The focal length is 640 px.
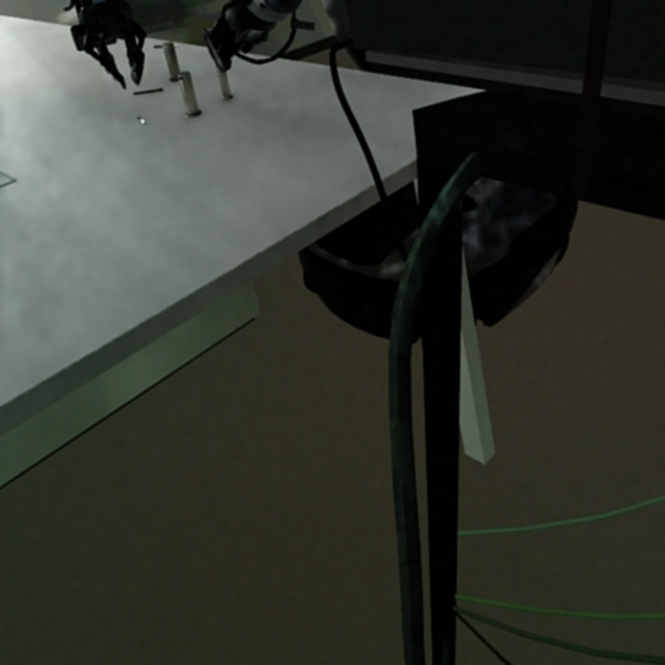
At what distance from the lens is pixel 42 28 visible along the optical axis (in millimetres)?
1758

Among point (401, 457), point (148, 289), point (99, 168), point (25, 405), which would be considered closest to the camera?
point (401, 457)

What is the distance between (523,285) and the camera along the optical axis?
1.568 m

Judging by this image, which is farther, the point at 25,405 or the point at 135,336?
the point at 135,336

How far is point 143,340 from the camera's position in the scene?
588mm

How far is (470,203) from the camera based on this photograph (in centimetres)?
140.4

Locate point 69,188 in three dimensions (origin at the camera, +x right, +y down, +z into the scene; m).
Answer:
(-0.350, -0.191, 0.845)

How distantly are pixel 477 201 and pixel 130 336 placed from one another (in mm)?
1038

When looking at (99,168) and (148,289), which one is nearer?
(148,289)

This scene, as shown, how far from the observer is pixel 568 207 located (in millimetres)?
1594

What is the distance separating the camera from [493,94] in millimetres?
475

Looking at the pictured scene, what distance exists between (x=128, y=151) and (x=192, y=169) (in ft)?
0.486

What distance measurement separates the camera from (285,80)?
1.113 metres

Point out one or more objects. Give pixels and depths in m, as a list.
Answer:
- metal pin (188, 92): 0.996 m

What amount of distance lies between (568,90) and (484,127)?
0.232 ft

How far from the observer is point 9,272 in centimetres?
68.2

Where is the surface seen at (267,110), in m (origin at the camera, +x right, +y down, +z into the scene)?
(-0.102, -0.348, 0.999)

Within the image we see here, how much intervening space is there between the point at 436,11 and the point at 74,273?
435 millimetres
